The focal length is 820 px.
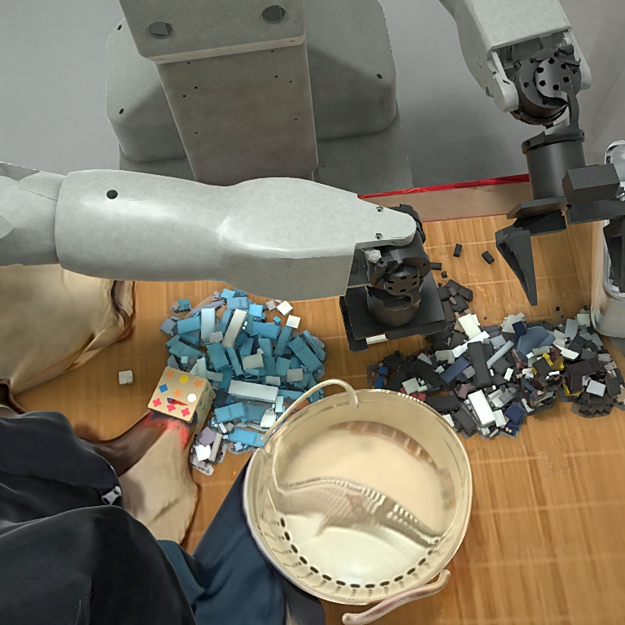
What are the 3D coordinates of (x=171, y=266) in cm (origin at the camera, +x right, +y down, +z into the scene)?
(-13.2, -4.3, 76.1)

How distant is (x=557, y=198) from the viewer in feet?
2.628

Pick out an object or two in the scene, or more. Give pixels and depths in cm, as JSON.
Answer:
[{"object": "patterned beige cube", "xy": [187, 390], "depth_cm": 96.6}]

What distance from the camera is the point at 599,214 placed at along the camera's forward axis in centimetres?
80.0

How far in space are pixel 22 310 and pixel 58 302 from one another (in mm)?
45

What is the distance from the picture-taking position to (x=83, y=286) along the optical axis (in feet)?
3.341

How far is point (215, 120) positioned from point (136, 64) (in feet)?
1.098

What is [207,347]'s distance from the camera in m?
1.018

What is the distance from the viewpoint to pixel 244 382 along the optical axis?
100.3 centimetres

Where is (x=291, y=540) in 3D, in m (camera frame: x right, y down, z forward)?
(-0.024, 0.261, 0.935)

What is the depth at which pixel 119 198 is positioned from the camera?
74.5 centimetres

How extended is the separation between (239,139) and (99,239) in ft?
1.419

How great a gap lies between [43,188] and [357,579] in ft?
1.754

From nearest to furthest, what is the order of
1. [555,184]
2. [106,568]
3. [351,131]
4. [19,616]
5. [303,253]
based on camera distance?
[19,616]
[106,568]
[303,253]
[555,184]
[351,131]

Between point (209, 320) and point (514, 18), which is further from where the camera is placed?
point (209, 320)

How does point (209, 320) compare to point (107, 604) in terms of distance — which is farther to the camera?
point (209, 320)

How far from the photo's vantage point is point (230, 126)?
3.614ft

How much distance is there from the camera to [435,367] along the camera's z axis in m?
0.998
